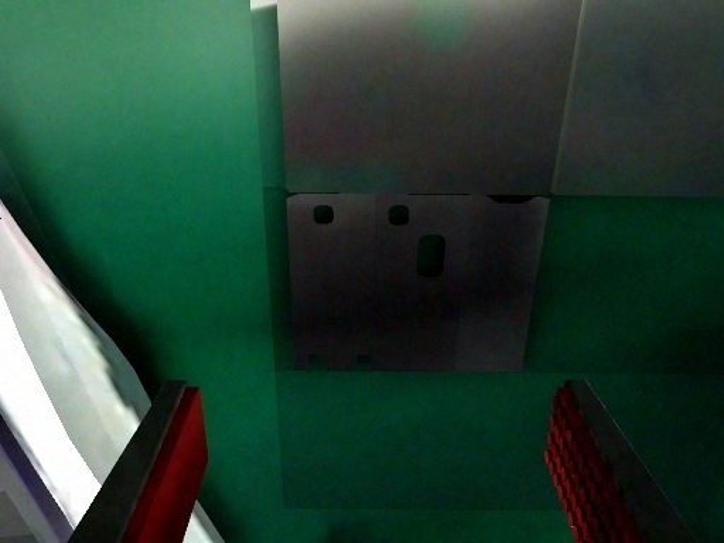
Query: camera to the surface at (7, 44) longer than camera to the surface at (152, 354)?
Result: No
Query: What's the distance between the surface at (7, 44) and the surface at (495, 267)?
Result: Approx. 5.4 inches
Query: If you measured straight from the surface at (16, 368) to the surface at (441, 33) with a ruler, what would you get?
Result: Approx. 5.6 inches
